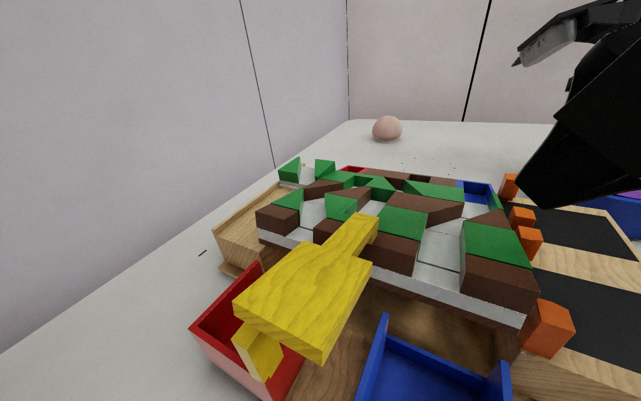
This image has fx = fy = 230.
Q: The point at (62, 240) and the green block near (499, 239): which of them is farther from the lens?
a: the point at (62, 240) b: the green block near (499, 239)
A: a
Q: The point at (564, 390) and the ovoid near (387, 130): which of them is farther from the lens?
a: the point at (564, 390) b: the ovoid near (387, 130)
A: b
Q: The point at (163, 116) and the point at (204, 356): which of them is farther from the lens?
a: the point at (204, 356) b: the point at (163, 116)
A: b
